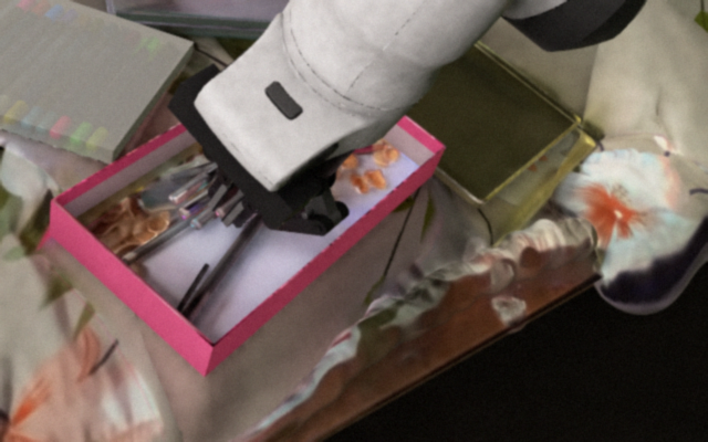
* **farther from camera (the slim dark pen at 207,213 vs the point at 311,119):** the slim dark pen at 207,213
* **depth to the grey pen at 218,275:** 65.6 centimetres
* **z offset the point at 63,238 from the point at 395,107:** 16.0 centimetres
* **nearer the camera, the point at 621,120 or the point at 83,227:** the point at 83,227
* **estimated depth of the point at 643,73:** 95.1 centimetres
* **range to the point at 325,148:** 47.5 centimetres
